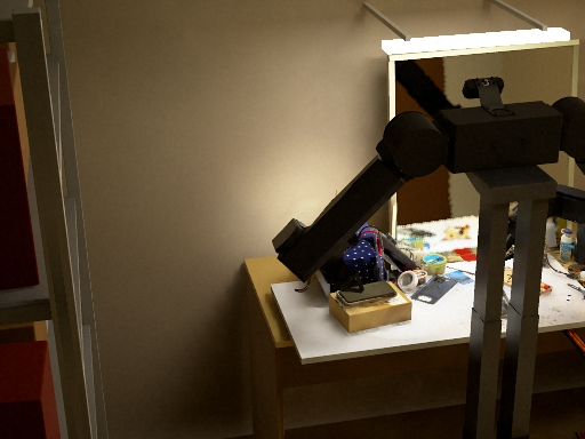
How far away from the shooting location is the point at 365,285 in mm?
2833

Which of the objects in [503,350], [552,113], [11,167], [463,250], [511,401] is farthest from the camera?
[463,250]

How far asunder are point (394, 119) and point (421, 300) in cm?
76.4

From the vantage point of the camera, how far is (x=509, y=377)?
250.8cm

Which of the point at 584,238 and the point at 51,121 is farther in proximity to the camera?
the point at 584,238

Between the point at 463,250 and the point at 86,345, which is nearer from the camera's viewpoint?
the point at 86,345

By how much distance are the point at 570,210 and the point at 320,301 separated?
0.740 meters

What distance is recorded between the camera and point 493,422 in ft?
8.213

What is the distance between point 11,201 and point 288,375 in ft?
5.588

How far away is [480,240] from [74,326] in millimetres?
1284

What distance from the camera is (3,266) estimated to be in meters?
1.290

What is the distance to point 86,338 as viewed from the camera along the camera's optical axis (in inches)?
100.97

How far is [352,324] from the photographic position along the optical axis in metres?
2.751

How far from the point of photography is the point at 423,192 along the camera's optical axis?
309.8 centimetres

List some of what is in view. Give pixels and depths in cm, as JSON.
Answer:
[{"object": "small bottle", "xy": [568, 250], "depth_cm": 317.9}, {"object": "cardboard box", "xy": [394, 311], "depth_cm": 278.7}, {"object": "gray phone back cover", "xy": [424, 290], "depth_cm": 296.8}]

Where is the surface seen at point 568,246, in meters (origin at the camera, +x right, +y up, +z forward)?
(0.858, -0.083, 3.173)

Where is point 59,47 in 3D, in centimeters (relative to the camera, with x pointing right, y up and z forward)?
(-53.0, 39.2, 232.7)

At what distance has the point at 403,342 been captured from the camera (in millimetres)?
2716
